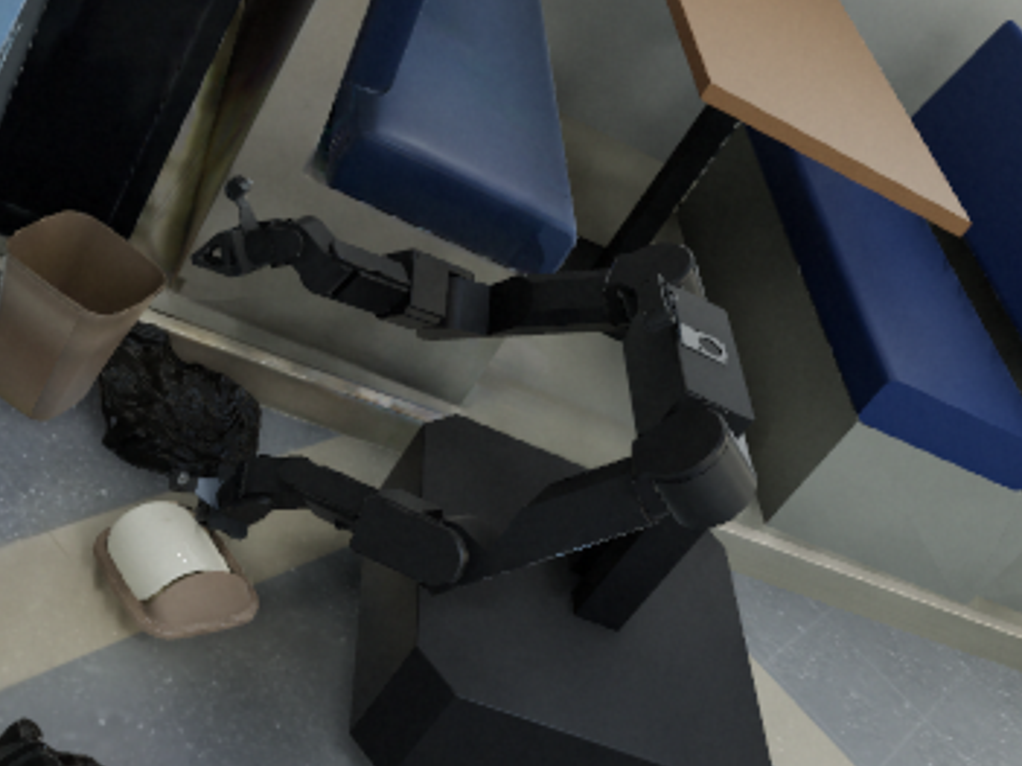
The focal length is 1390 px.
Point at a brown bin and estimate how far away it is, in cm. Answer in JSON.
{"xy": [85, 318], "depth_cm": 200.0}
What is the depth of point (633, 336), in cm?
200.4
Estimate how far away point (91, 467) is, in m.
2.148
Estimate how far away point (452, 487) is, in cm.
218.3
